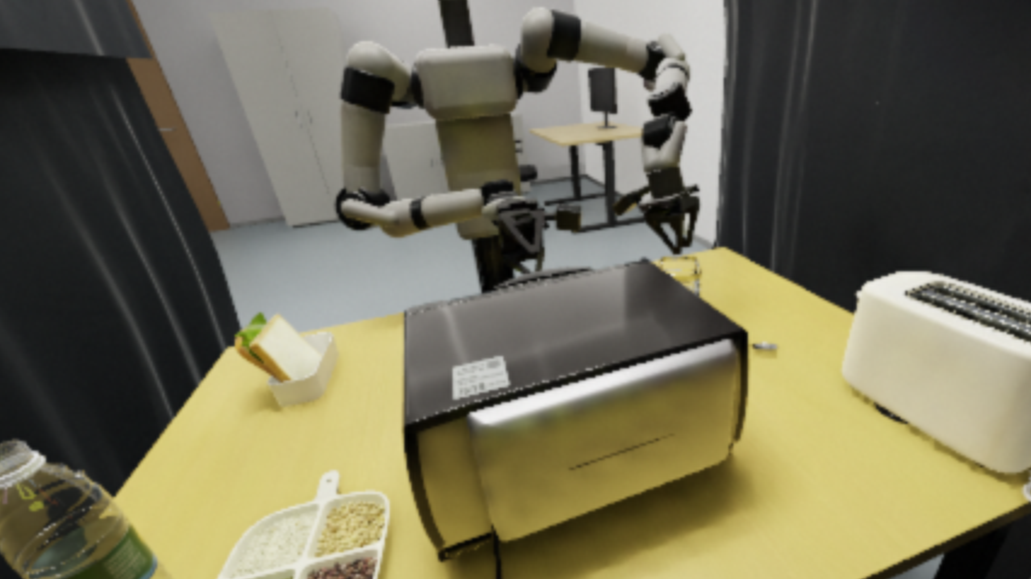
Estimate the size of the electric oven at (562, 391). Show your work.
Physical span ≈ 34.9 cm
Endpoints: (404, 441), (747, 334)
Span in pixels = √((747 - 404)² + (441 - 334)²) = 359 px
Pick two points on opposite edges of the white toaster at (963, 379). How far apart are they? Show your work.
Physical span ≈ 20.0 cm
Endpoints: (942, 442), (993, 291)
Span in pixels = √((993 - 942)² + (442 - 291)²) = 159 px
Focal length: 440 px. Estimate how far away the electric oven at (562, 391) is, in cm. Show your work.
Depth = focal length · physical span / span in pixels = 440 · 34.9 / 359 = 42.8 cm
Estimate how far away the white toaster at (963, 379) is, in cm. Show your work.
Depth = focal length · physical span / span in pixels = 440 · 20.0 / 159 = 55.3 cm
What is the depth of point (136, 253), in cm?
134.3
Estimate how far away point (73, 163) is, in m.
1.188
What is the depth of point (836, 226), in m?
1.475
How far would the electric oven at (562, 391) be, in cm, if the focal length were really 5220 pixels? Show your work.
Depth = focal length · physical span / span in pixels = 5220 · 34.9 / 359 = 507.5 cm
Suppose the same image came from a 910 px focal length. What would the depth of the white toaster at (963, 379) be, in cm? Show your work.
Depth = focal length · physical span / span in pixels = 910 · 20.0 / 159 = 114.5 cm
